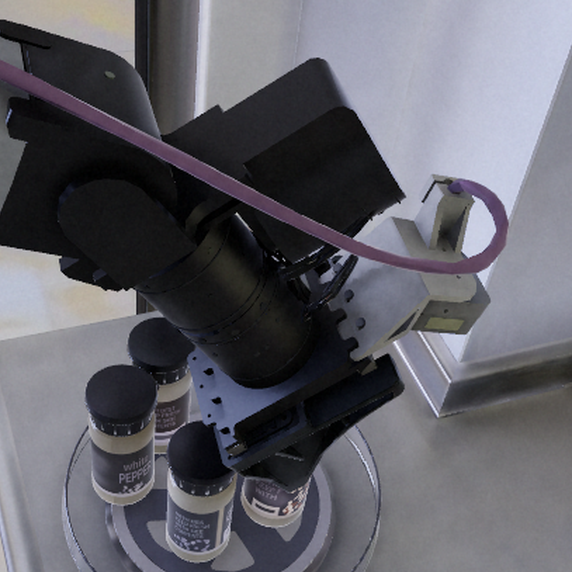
(1) Say how far the black capped spice jar at pixel 187,522 is from point 307,194. Measure in inches. Answer in a sentence.
Solution: In the real scene, the black capped spice jar at pixel 187,522 and point 307,194 are separated by 10.0 inches, point to point.
(2) Say how far point 44,127 is from point 125,226. Measure in inches. Answer in a sentence.
Solution: In the real scene, point 44,127 and point 125,226 are separated by 2.0 inches, point to point.
(3) Say how far point 28,197 is from point 218,368. Measure in inches. Answer in a sentence.
Solution: In the real scene, point 28,197 and point 218,368 are separated by 7.0 inches, point to point.
(4) Say how far point 287,106 is from point 392,273. Measure in inches. Answer in a sentence.
Solution: In the real scene, point 287,106 and point 392,273 are separated by 4.5 inches, point to point.
